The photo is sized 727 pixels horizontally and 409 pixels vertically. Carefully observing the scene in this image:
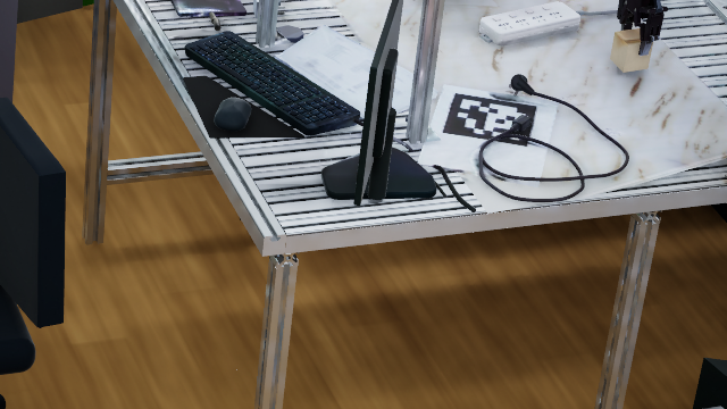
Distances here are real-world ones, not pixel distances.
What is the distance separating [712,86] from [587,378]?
0.758 metres

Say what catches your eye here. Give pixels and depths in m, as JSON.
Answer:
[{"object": "computer mouse", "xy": [239, 113], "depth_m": 4.376}, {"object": "block", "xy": [629, 40], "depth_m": 4.688}, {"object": "monitor", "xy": [381, 168], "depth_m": 4.169}, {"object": "white power strip", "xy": [540, 26], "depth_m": 4.797}, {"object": "black power cord", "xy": [517, 83], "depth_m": 4.563}, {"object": "black keyboard", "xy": [293, 107], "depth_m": 4.430}]

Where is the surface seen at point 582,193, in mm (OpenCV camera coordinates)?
(389, -19, 4315)

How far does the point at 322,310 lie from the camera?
5.256 m

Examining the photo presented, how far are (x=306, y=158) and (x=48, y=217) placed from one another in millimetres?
471

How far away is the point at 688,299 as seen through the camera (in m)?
5.447

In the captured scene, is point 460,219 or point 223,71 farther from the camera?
point 223,71

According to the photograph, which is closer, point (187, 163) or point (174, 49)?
point (174, 49)

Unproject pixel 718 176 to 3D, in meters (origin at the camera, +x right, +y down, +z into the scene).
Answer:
(0.647, -0.051, 4.420)

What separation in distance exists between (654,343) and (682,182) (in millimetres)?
956

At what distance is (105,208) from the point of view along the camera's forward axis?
5.346 meters

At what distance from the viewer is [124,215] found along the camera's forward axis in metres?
5.501

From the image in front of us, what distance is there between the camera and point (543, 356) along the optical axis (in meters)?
5.196

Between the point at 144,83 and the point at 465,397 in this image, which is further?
the point at 144,83

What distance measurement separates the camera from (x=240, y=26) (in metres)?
4.725

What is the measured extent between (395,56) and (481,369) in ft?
3.985

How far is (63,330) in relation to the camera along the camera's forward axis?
5.093m

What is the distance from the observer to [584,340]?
5264mm
